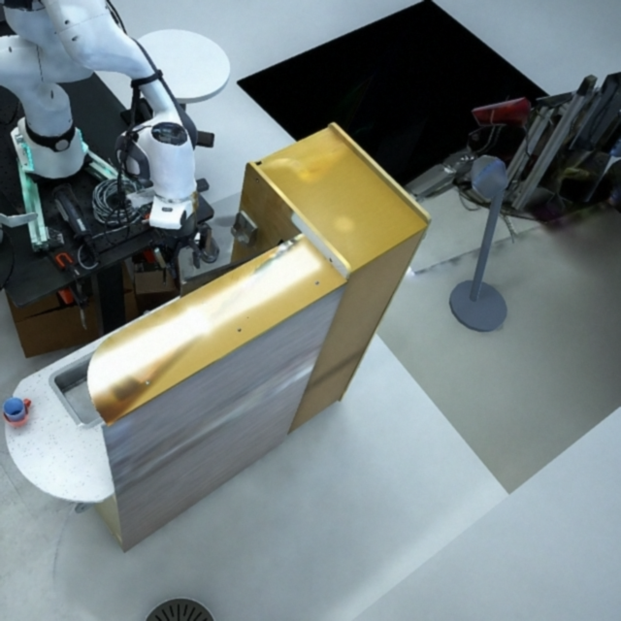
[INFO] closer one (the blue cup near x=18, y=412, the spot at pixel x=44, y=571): blue cup near x=18, y=412
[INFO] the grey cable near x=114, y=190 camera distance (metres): 1.98
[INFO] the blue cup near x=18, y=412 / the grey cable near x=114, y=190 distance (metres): 0.64
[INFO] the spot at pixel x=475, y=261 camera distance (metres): 3.10
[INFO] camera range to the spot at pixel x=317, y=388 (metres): 2.29
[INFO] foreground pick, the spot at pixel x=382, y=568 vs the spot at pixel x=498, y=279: spot at pixel x=382, y=568
